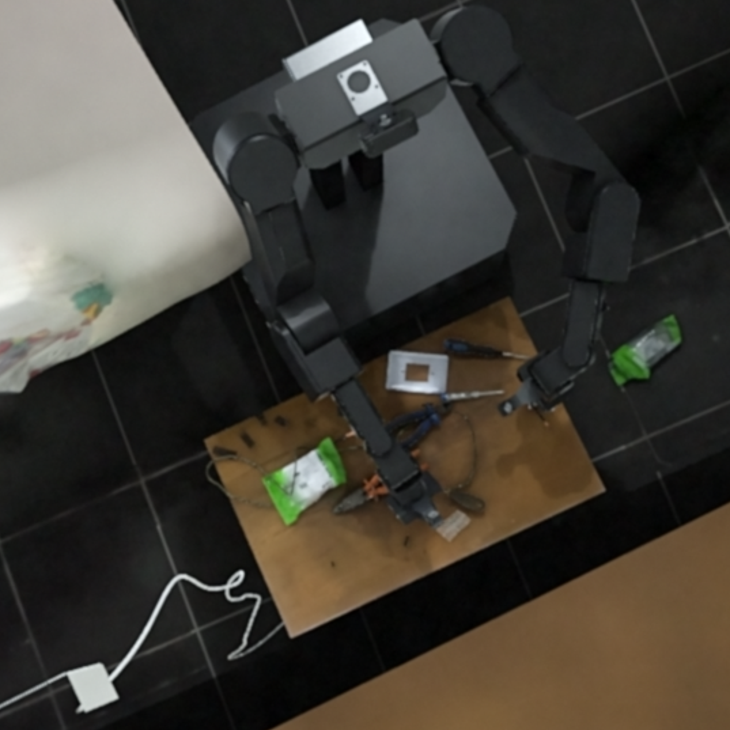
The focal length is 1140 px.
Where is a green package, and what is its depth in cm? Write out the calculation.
Pixel: (628, 355)
Edge pixels: (613, 377), (678, 329)
Size in pixels = √((678 − 613)² + (377 − 329)²) = 81 px
Real size ≈ 19.1 cm
Depth = focal length × real size / size in pixels = 1140 × 19.1 / 81 = 268.8 cm
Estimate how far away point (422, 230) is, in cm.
253.7
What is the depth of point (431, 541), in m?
2.279
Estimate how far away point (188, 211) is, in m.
2.195
